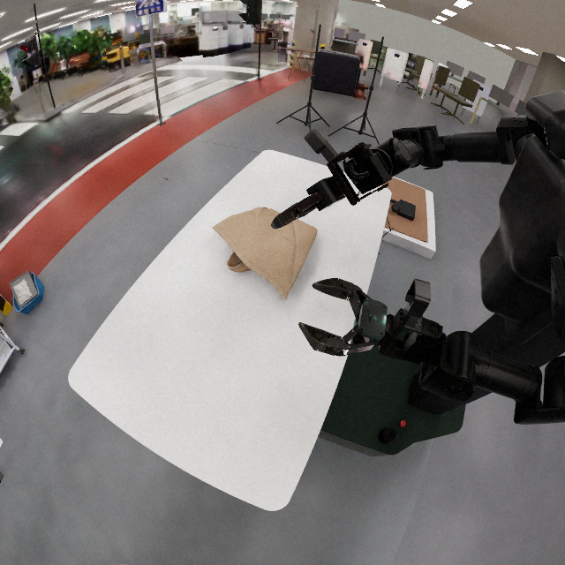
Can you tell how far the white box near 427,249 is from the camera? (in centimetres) I'd estimate 192.1 centimeters.
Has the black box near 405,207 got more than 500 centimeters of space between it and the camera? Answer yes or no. No
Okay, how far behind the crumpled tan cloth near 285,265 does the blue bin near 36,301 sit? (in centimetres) Approximately 69.1 centimeters.
